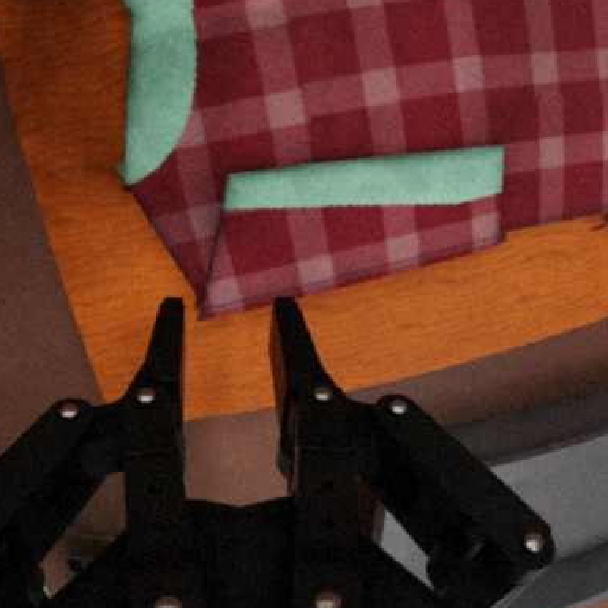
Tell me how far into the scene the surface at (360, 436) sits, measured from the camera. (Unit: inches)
5in
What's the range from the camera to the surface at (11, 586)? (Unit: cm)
9cm
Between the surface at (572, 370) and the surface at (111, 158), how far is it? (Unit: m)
0.39m
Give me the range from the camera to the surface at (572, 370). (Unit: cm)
42cm
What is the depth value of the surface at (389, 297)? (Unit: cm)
25cm
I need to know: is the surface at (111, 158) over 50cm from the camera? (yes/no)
no
